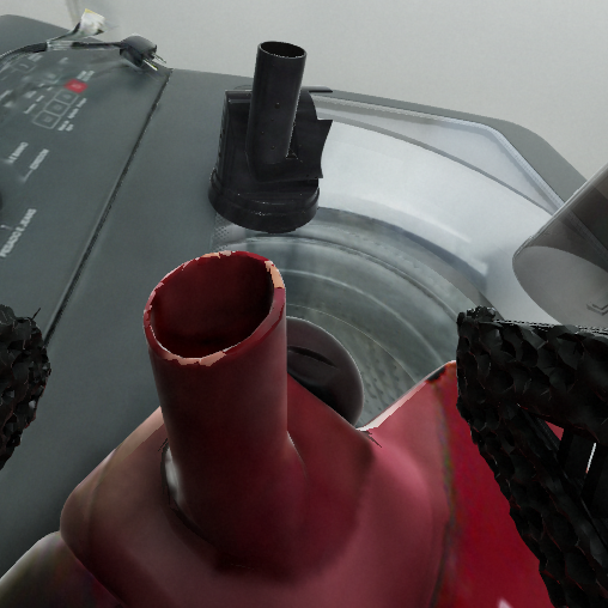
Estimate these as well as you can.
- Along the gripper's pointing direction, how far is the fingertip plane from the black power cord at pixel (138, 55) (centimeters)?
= 38.9
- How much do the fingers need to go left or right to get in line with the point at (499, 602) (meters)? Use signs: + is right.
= 0.074
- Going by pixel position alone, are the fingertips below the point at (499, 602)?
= no
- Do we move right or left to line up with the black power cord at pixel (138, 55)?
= left
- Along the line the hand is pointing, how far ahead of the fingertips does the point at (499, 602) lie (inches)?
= 0.4
